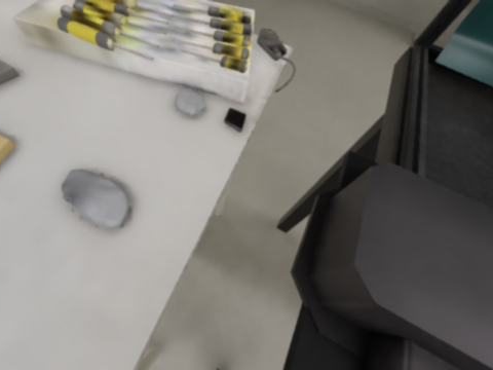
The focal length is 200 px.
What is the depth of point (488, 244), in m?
0.101
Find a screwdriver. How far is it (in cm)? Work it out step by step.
Pixel: (93, 24)
Endpoints: (60, 9), (159, 46)
Size in the image = sqrt((159 - 60)**2 + (46 - 9)**2) = 106 px
Physical size ~ 12.8 cm
Depth = focal length * physical size / size in the image = 200 * 12.8 / 106 = 24.2 cm
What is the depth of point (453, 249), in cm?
9.7
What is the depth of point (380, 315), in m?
0.088
